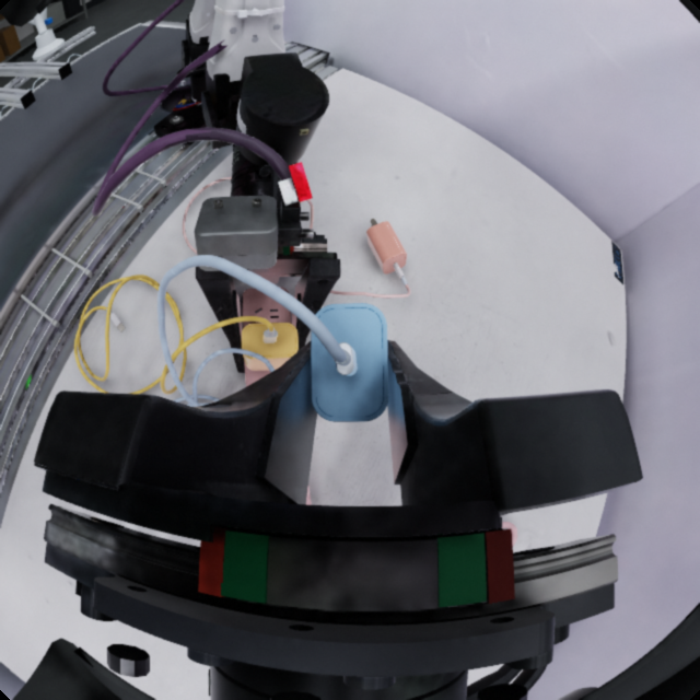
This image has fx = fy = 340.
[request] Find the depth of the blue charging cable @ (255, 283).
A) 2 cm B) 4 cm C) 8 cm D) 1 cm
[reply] C
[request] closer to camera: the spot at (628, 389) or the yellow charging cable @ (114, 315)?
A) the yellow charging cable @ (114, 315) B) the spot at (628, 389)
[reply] A
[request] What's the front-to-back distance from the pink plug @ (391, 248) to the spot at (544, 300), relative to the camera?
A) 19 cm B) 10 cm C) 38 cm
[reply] B
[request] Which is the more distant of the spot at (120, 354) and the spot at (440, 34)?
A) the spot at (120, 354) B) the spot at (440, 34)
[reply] B
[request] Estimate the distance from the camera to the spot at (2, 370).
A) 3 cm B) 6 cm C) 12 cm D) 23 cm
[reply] D
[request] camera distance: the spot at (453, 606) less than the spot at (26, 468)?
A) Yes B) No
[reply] A
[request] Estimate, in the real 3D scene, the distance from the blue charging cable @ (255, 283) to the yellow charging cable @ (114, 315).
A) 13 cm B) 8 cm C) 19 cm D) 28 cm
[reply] D
